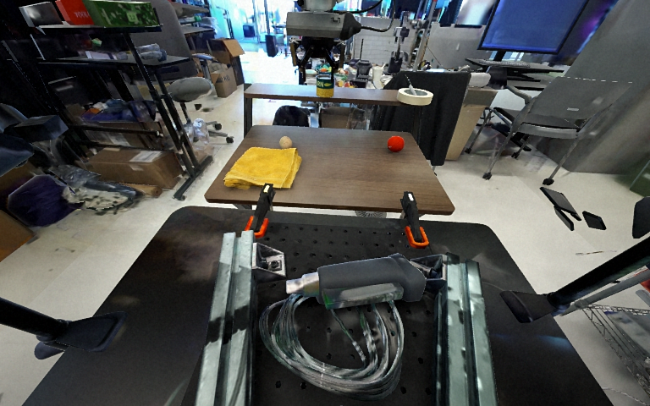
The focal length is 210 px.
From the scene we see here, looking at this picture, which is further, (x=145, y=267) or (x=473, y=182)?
(x=473, y=182)

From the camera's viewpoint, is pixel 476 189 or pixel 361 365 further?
pixel 476 189

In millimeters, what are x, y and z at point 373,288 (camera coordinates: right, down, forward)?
(54, 95, 232)

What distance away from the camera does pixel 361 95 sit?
75.3cm

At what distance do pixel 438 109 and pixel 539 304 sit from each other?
142.2cm

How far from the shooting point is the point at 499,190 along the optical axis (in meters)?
1.767

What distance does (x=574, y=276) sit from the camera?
1.202 meters

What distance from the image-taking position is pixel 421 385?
0.212m

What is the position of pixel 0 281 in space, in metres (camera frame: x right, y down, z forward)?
(-1.602, 0.386, 1.032)

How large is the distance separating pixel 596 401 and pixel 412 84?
4.804 ft

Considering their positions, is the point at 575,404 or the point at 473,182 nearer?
the point at 575,404

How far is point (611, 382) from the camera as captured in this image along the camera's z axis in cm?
85.1

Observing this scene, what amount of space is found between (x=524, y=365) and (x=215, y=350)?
0.336 meters

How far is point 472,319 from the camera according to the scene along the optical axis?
0.223 m

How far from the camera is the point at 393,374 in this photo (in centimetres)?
20.9

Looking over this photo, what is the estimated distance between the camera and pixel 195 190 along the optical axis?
158.7 centimetres

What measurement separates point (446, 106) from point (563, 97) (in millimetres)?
829

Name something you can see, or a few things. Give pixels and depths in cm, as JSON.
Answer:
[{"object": "yellow towel", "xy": [277, 170], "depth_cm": 59.7}, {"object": "cream masking tape roll", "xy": [423, 100], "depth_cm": 67.9}, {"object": "side chair", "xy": [557, 94], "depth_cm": 142.3}]
